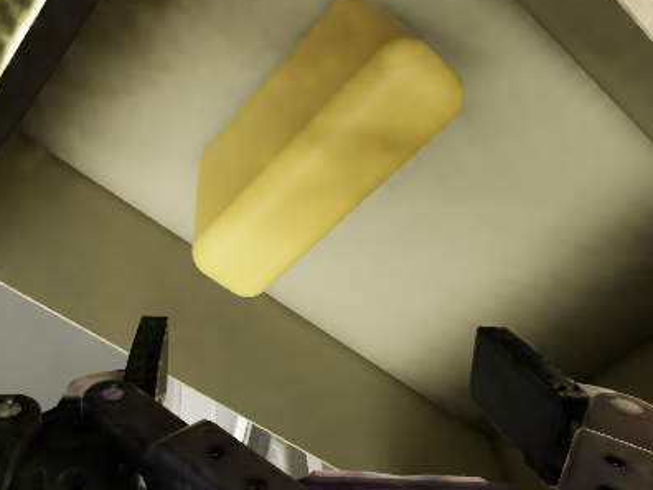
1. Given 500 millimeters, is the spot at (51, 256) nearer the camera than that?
yes
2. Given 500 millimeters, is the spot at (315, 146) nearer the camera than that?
yes
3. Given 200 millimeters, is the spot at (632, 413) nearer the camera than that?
yes
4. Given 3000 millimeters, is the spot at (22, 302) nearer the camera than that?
yes
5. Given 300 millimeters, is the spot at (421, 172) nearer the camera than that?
no
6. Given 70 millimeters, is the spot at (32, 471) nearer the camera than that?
no
